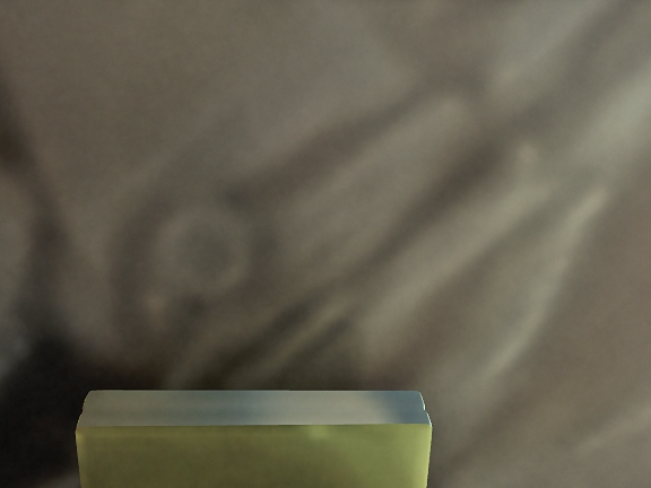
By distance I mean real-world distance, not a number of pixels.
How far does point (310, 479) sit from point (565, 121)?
0.164ft

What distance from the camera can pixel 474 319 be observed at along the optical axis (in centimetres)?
11.2

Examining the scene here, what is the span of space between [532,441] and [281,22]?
0.06m

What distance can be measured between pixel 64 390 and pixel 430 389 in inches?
1.84

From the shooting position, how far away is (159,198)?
10.3 centimetres

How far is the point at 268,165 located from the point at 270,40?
0.01 m

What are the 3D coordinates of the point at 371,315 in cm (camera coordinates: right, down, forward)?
(0.6, 0.9, 11.0)

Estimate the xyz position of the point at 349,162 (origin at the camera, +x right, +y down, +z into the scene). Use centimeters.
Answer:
(0.3, -1.0, 10.3)

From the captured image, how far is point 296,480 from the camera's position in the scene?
0.10 m

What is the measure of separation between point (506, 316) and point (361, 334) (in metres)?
0.02

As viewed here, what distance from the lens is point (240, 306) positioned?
0.11 meters

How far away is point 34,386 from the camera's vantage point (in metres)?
0.11

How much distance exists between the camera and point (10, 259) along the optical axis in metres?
0.10

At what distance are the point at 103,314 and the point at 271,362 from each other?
2.2 centimetres

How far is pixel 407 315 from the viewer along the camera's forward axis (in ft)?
0.36

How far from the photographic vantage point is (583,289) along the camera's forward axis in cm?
11.1

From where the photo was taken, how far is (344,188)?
0.342ft

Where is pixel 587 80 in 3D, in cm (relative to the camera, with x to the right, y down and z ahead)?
(3.0, -1.9, 10.2)

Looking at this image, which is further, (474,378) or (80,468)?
(474,378)

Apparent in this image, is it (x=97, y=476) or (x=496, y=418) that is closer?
(x=97, y=476)
